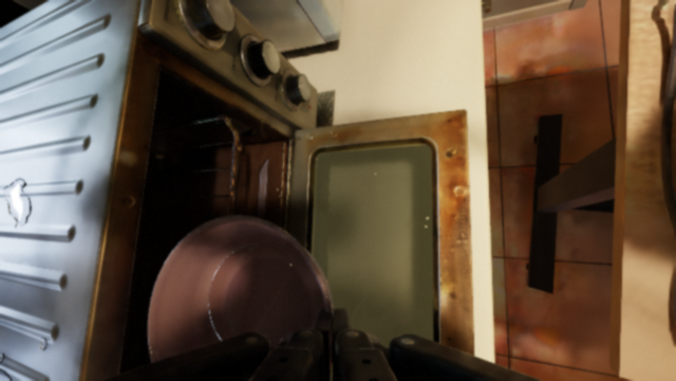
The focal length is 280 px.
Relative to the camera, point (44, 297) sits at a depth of 0.172 m.
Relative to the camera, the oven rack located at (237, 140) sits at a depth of 0.272 m.
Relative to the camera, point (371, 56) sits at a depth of 0.395 m.
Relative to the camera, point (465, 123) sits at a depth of 0.267 m.
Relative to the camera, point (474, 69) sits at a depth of 0.337 m.
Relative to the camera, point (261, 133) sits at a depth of 0.324 m.
